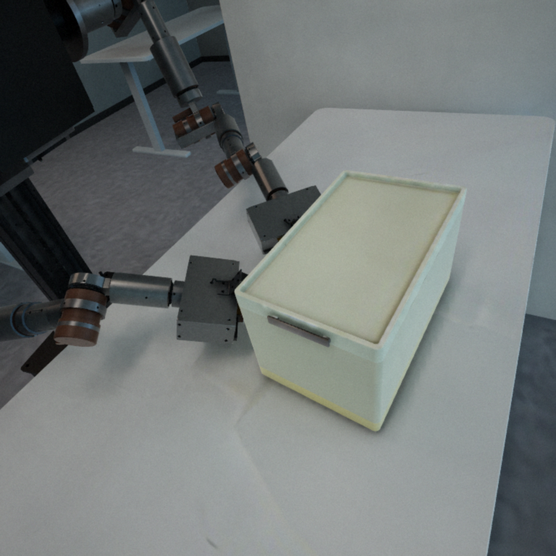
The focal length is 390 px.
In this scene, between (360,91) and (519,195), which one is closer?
(519,195)

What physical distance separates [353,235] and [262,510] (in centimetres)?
36.2

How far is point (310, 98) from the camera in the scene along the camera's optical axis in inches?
53.88

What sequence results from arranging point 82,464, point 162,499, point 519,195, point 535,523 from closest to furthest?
point 162,499 < point 82,464 < point 519,195 < point 535,523

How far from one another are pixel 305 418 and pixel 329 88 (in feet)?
3.767

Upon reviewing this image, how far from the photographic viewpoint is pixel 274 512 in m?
0.460

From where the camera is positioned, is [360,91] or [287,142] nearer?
[287,142]

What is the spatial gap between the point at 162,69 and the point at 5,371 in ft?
5.169

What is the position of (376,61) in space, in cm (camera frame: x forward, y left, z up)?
(119.0, -30.2, 66.4)

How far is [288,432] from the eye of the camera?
52.7 cm

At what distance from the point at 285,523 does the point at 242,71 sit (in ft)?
4.695

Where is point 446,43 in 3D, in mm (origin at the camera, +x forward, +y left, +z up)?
(1076, -468, 651)

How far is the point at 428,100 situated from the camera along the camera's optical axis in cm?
119.4

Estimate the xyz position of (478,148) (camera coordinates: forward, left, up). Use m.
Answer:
(0.983, -0.511, 0.330)

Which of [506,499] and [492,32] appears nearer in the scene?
[492,32]

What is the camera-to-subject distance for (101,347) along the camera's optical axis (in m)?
0.695

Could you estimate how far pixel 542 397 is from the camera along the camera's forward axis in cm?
130.6

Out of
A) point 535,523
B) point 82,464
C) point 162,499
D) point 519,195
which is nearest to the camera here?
point 162,499

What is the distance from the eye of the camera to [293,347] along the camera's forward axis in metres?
0.474

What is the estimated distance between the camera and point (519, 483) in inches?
44.74

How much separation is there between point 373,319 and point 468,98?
1031mm

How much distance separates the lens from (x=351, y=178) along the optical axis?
631mm

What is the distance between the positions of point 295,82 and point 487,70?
23.72 inches
